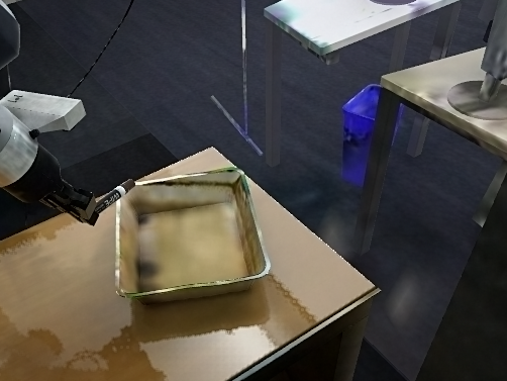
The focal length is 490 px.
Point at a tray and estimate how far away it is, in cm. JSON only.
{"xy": [186, 230], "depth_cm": 96.6}
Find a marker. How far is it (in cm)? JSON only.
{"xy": [120, 193], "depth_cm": 81.2}
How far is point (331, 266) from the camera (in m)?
0.873
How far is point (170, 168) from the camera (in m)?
1.114
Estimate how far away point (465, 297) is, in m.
1.031
